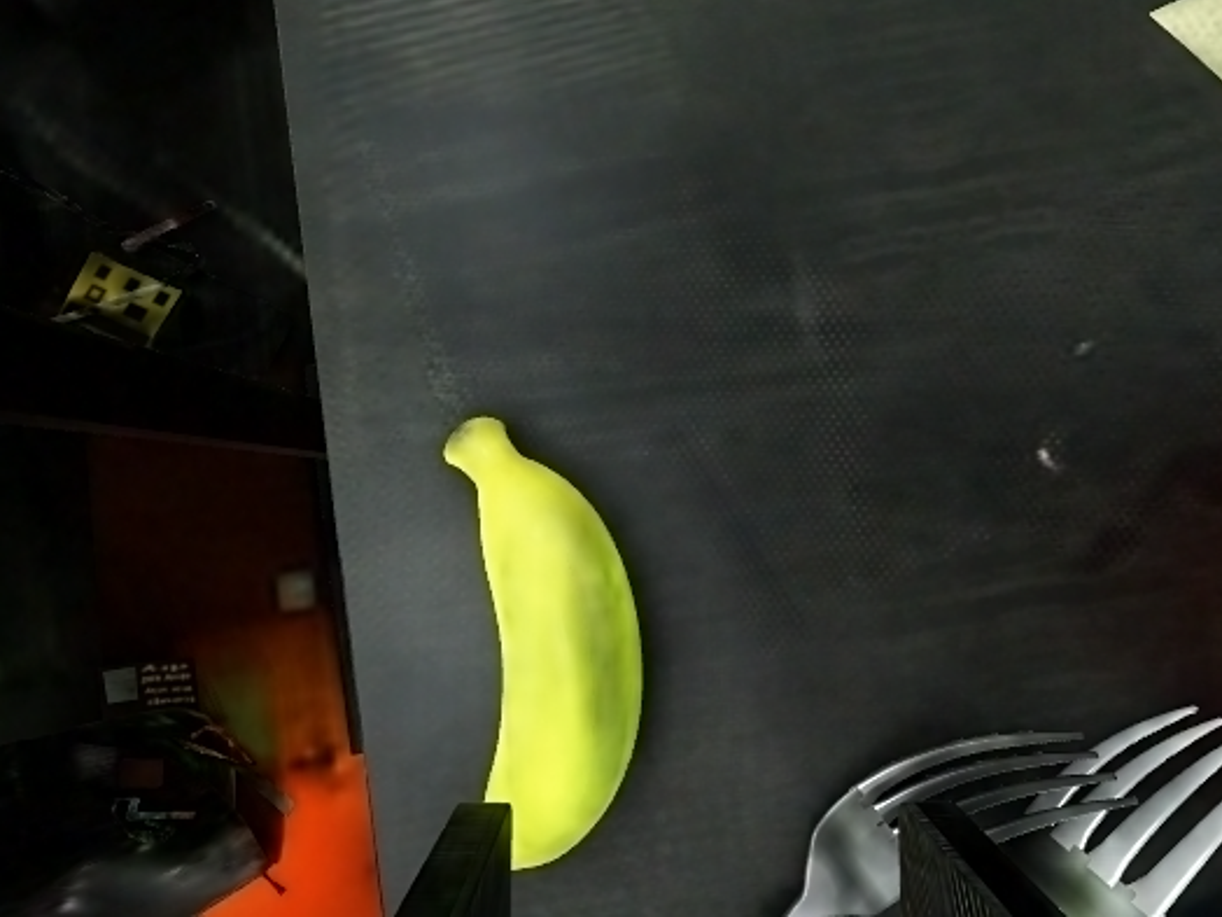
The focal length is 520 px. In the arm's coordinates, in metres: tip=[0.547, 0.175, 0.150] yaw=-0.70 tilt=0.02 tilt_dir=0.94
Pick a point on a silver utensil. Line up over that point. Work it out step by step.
Silver utensil: pixel (1066, 880)
Going straight down, the gripper lands at: (674, 697)
Gap right in the picture: about 0.082 m
Gap up in the picture: about -0.031 m
Picture right, in the arm's axes = (cos(yaw), sin(yaw)) = (cos(-0.70), sin(-0.70)) = (0.765, -0.644)
Picture up, in the arm's axes = (-sin(yaw), cos(yaw)) = (0.644, 0.765)
Move = gap right * picture right + gap up * picture up = 0.082 * (0.765, -0.644) + (-0.031) * (0.644, 0.765) = (0.043, -0.077) m
New position = tip + move = (0.547, 0.175) + (0.043, -0.077) = (0.590, 0.098) m
Length of the move = sqrt(0.043^2 + (-0.077)^2) = 0.088 m
Already lined up (within 0.02 m)? 0.088 >= 0.02, so no
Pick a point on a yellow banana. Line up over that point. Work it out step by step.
Yellow banana: pixel (546, 579)
Going straight down, the gripper lands at: (674, 697)
Gap right in the picture: about -0.026 m
Gap up in the picture: about 0.033 m
Picture right, in the arm's axes = (cos(yaw), sin(yaw)) = (cos(-0.70), sin(-0.70)) = (0.765, -0.644)
Picture up, in the arm's axes = (-sin(yaw), cos(yaw)) = (0.644, 0.765)
Move = gap right * picture right + gap up * picture up = -0.026 * (0.765, -0.644) + 0.033 * (0.644, 0.765) = (0.001, 0.042) m
New position = tip + move = (0.547, 0.175) + (0.001, 0.042) = (0.548, 0.217) m
Length of the move = sqrt(0.001^2 + 0.042^2) = 0.042 m
Already lined up (within 0.02 m)? 0.042 >= 0.02, so no
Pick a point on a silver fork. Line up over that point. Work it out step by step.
Silver fork: pixel (850, 883)
Going straight down, the gripper lands at: (674, 697)
Gap right in the picture: about 0.041 m
Gap up in the picture: about -0.040 m
Picture right, in the arm's axes = (cos(yaw), sin(yaw)) = (cos(-0.70), sin(-0.70)) = (0.765, -0.644)
Picture up, in the arm's axes = (-sin(yaw), cos(yaw)) = (0.644, 0.765)
Move = gap right * picture right + gap up * picture up = 0.041 * (0.765, -0.644) + (-0.040) * (0.644, 0.765) = (0.006, -0.057) m
New position = tip + move = (0.547, 0.175) + (0.006, -0.057) = (0.553, 0.118) m
Length of the move = sqrt(0.006^2 + (-0.057)^2) = 0.057 m
Already lined up (within 0.02 m)? 0.057 >= 0.02, so no
